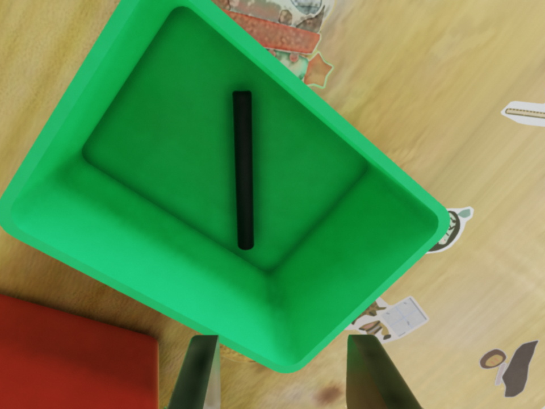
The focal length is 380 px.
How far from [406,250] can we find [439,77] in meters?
0.101

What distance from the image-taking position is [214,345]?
9.3 centimetres

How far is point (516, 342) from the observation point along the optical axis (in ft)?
0.998

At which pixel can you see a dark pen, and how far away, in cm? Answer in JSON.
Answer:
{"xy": [241, 116], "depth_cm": 18.7}

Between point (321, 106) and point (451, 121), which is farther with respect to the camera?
point (451, 121)

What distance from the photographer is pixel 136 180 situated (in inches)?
8.00

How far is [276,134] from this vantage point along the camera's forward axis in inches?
8.01

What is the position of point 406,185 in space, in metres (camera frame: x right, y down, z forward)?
(0.050, -0.007, 0.146)

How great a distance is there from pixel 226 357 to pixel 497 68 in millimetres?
244

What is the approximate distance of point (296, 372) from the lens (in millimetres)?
286

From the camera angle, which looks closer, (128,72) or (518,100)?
(128,72)

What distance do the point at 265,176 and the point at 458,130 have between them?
11.2 centimetres

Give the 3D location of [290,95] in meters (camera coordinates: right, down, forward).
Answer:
(0.009, -0.056, 0.196)

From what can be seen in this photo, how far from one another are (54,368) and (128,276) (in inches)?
3.46

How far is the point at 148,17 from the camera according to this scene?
13.4 centimetres

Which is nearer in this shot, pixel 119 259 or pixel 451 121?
pixel 119 259

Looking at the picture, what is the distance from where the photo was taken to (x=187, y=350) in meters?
0.091

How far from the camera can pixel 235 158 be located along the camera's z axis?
0.649ft
